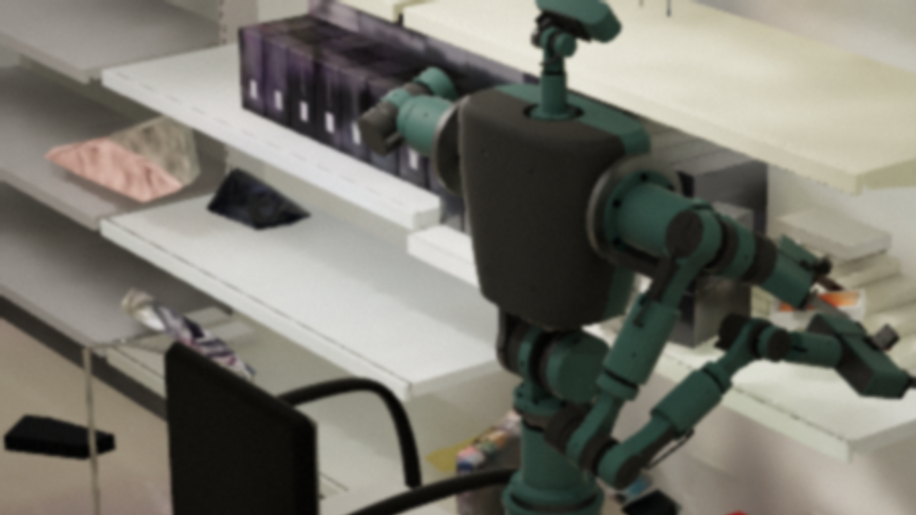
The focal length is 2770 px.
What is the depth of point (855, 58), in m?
4.691
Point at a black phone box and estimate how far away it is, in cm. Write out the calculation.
Pixel: (357, 98)
Edge pixels: (347, 154), (365, 65)
Span in pixels = sqrt((365 - 347)**2 + (154 - 65)**2) = 91 px
Actual span ~ 18.4 cm
Distance = focal length * actual span / span in pixels = 2770 * 18.4 / 91 = 560.1 cm
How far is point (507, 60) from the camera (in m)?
4.775
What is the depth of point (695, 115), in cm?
440.0
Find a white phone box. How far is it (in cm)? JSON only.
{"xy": [906, 285], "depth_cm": 468.4}
